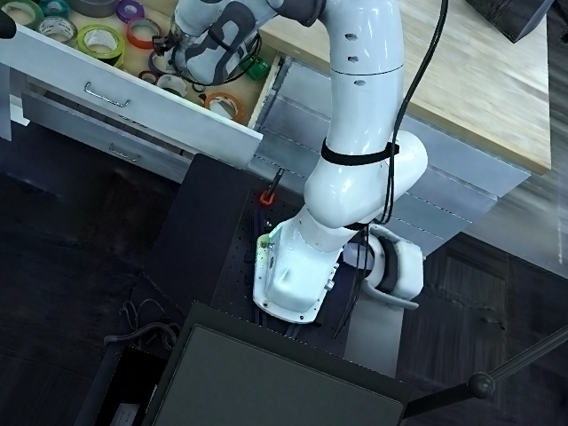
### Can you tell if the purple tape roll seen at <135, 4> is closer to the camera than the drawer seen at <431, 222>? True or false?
true

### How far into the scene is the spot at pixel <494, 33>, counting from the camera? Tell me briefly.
5.9 feet or so.

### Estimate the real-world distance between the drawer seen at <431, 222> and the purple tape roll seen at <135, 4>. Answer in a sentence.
That's roughly 3.8 feet.

